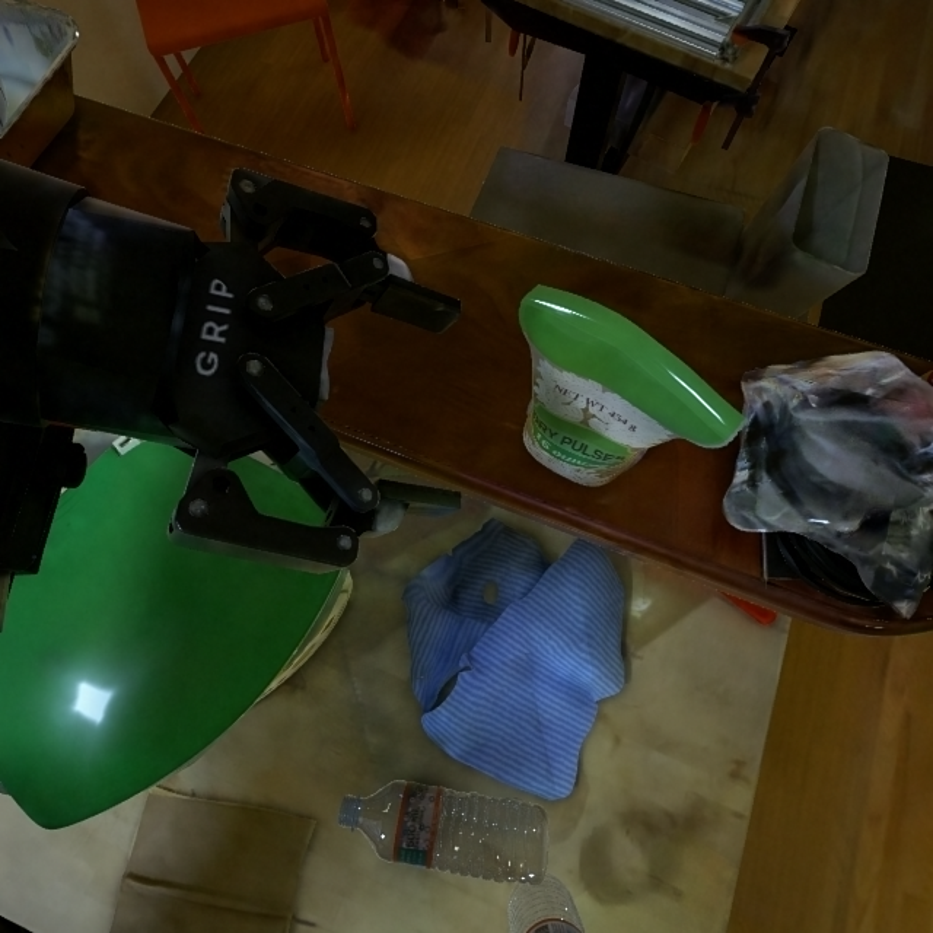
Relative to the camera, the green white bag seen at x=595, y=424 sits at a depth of 32.9 centimeters.
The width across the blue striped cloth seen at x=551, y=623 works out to 24.3 centimeters.
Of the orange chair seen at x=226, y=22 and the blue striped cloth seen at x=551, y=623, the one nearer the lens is the blue striped cloth.
